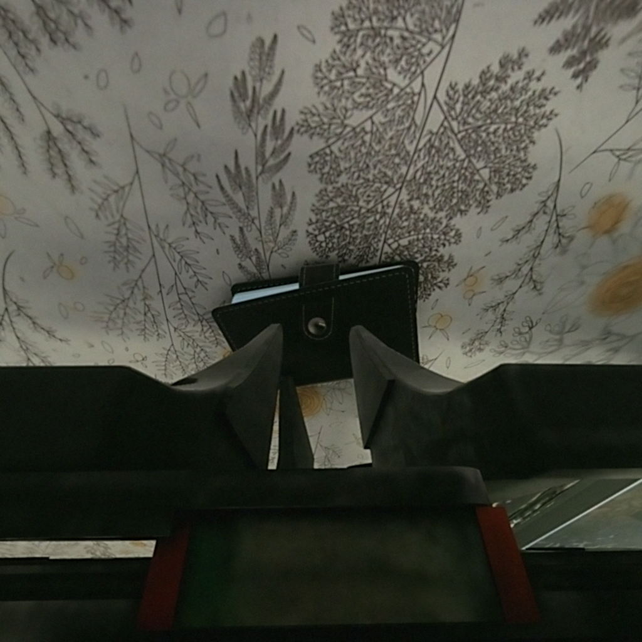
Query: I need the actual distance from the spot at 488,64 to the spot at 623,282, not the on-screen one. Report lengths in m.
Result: Straight line: 0.146 metres.
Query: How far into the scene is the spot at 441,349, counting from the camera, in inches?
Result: I'd say 8.1 inches.
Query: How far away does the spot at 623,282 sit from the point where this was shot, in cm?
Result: The depth is 17.6 centimetres.
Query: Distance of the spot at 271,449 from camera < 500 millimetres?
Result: yes
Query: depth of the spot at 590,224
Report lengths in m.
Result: Estimated at 0.155 metres.
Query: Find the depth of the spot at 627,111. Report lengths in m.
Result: About 0.127 metres.
